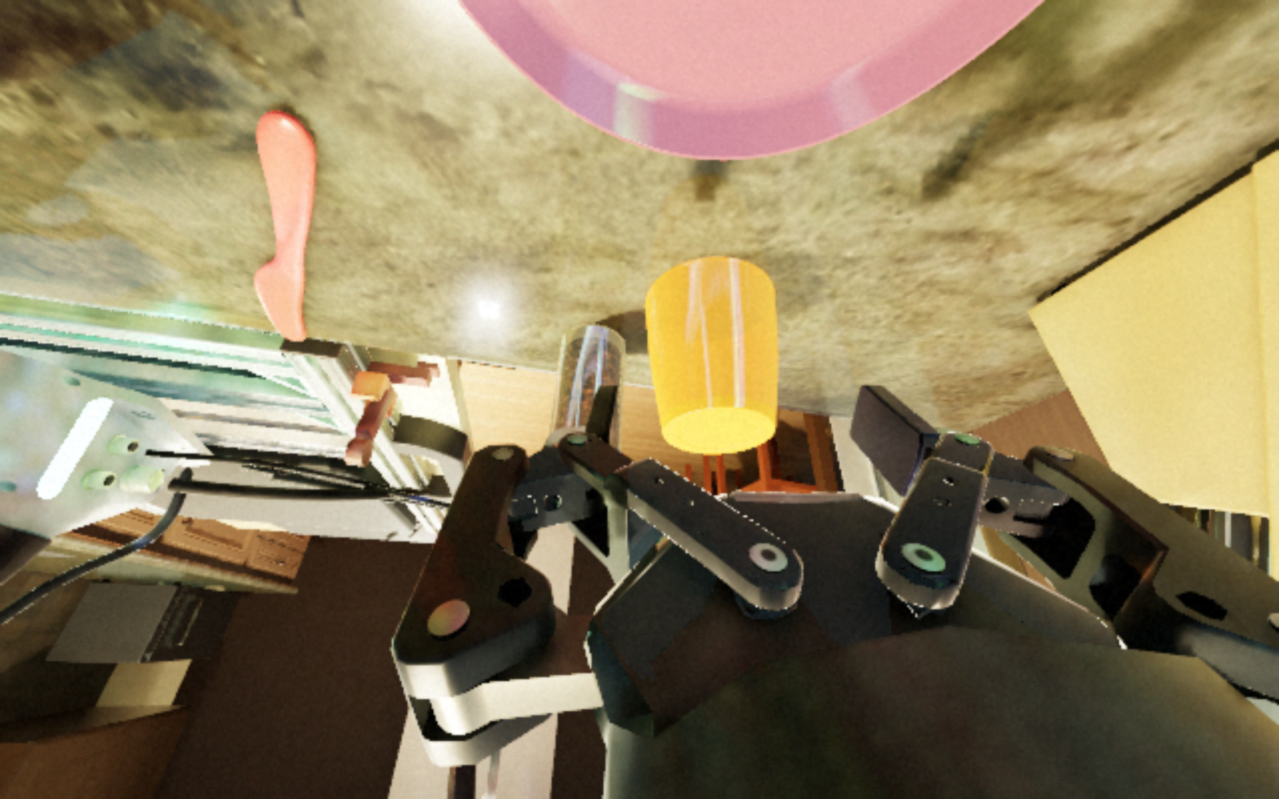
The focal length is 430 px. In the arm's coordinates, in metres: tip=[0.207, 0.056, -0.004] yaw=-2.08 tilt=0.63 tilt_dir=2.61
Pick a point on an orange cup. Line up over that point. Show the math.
Orange cup: pixel (704, 296)
Going straight down, the gripper lands at: (714, 241)
Offset right in the picture ~ -0.005 m
Offset up in the picture ~ -0.012 m
Picture right, in the arm's axes = (cos(yaw), sin(yaw)) = (cos(-2.08), sin(-2.08)) = (-0.487, -0.873)
Picture up, in the arm's axes = (-sin(yaw), cos(yaw)) = (0.873, -0.487)
Move = offset right * picture right + offset up * picture up = -0.005 * (-0.487, -0.873) + (-0.012) * (0.873, -0.487) = (-0.008, 0.010) m
New position = tip + move = (0.207, 0.056) + (-0.008, 0.010) = (0.199, 0.066) m
Length of the move = sqrt((-0.008)**2 + 0.010**2) = 0.013 m
Lined up before the move (within 0.02 m)? 0.013 < 0.02, so yes
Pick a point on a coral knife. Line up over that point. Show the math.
Coral knife: pixel (298, 172)
Going straight down, the gripper lands at: (714, 241)
Offset right in the picture ~ -0.181 m
Offset up in the picture ~ 0.039 m
Picture right, in the arm's axes = (cos(yaw), sin(yaw)) = (cos(-2.08), sin(-2.08)) = (-0.487, -0.873)
Picture up, in the arm's axes = (-sin(yaw), cos(yaw)) = (0.873, -0.487)
Move = offset right * picture right + offset up * picture up = -0.181 * (-0.487, -0.873) + 0.039 * (0.873, -0.487) = (0.122, 0.139) m
New position = tip + move = (0.207, 0.056) + (0.122, 0.139) = (0.329, 0.195) m
Length of the move = sqrt(0.122**2 + 0.139**2) = 0.185 m
Lined up before the move (within 0.02 m)? 0.185 >= 0.02, so no
